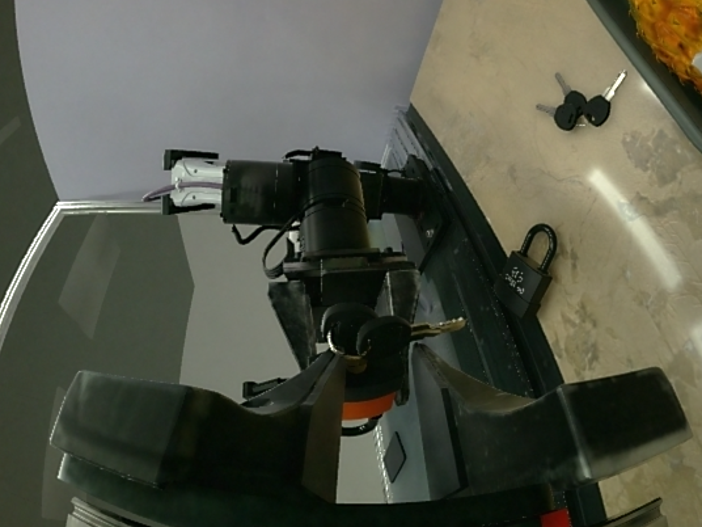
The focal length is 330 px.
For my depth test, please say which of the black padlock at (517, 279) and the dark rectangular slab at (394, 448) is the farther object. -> The dark rectangular slab is farther.
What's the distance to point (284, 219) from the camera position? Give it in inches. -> Maybe 10.4 inches.
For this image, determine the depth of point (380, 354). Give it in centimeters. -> It's roughly 13.3 centimeters from the lens.
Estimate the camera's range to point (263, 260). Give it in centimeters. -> 24.4 centimeters.
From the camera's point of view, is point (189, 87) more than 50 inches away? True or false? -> False.
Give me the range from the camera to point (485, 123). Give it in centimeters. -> About 37.9 centimeters from the camera.
